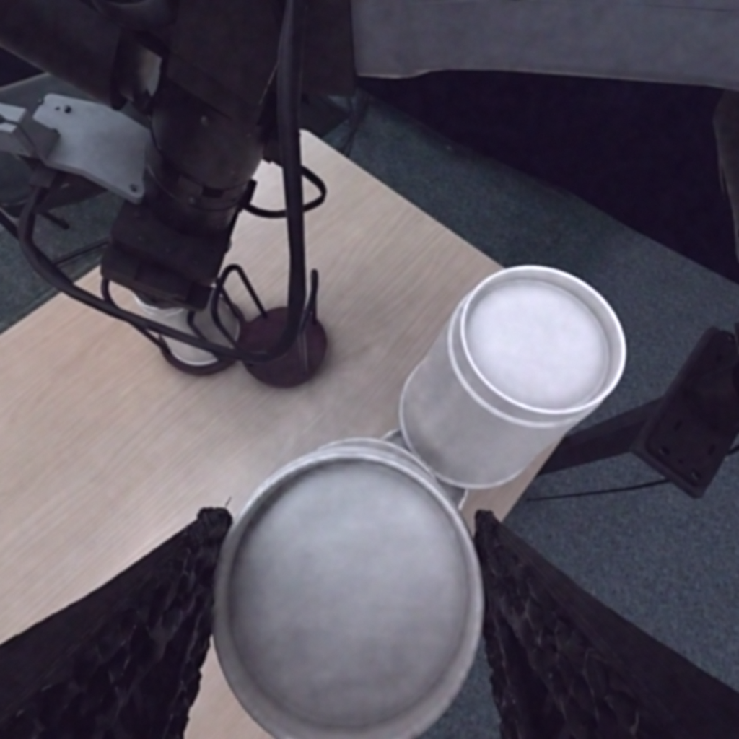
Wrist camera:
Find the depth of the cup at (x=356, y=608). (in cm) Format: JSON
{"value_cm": 8.9}
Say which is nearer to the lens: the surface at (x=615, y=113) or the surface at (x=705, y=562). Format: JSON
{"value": "surface at (x=705, y=562)"}
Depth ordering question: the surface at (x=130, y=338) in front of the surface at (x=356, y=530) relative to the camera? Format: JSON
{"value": false}
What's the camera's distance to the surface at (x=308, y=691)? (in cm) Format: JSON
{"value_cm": 8.5}
